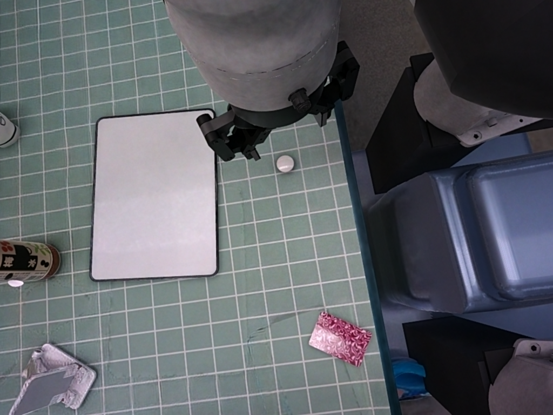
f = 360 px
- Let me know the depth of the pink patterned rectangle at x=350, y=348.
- Roughly 0.566 metres.
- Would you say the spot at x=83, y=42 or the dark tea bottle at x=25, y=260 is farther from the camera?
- The spot at x=83, y=42 is deeper.
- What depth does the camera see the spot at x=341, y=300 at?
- 0.581 metres from the camera.
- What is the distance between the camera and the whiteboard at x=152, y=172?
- I'd say 0.640 metres.
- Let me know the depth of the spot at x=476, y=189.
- It's 0.579 metres away.
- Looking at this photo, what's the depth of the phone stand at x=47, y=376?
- 0.520 metres from the camera.
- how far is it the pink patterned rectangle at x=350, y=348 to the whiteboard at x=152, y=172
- They're about 0.443 metres apart.
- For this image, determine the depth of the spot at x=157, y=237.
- 0.619 metres from the camera.
